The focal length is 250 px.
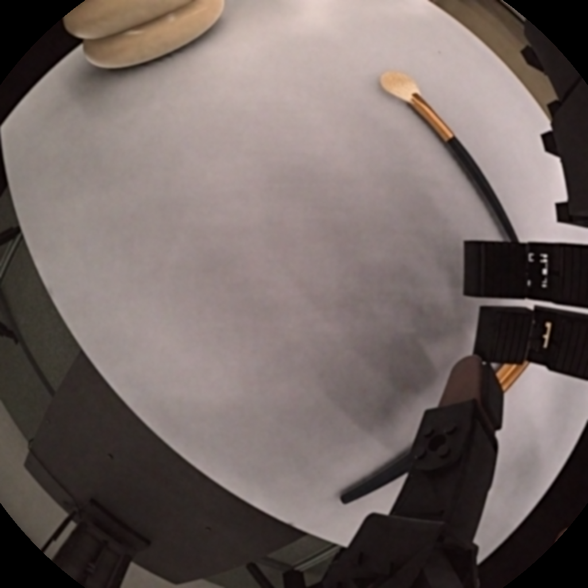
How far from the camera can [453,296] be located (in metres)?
0.111

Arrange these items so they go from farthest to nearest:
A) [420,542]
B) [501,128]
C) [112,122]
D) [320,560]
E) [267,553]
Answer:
[320,560] > [267,553] > [501,128] > [112,122] > [420,542]

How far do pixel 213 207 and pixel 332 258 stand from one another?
2.16 inches

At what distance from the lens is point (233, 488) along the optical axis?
0.097 m

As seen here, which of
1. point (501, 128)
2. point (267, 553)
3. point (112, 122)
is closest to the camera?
point (112, 122)

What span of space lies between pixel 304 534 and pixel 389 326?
0.510m

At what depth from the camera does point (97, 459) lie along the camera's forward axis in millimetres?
282

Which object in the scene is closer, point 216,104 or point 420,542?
point 420,542

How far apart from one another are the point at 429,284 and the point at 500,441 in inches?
5.86

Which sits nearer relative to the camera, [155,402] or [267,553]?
[155,402]

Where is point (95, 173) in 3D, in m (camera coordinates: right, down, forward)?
(-0.103, -0.062, 0.089)

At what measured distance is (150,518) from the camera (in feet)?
0.952

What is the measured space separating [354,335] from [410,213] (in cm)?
6.5

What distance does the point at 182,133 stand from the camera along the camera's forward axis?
0.311ft

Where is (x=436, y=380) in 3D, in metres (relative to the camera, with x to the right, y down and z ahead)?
(0.074, 0.045, 0.109)

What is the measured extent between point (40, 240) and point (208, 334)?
11.6cm

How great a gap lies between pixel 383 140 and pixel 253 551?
666 mm

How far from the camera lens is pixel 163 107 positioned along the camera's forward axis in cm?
9.3

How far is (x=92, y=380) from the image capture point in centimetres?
28.7

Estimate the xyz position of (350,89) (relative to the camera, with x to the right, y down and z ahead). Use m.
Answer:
(0.032, -0.116, 0.105)

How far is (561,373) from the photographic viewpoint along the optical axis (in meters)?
0.056

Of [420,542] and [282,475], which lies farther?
[282,475]

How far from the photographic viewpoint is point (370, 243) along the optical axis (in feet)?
0.344
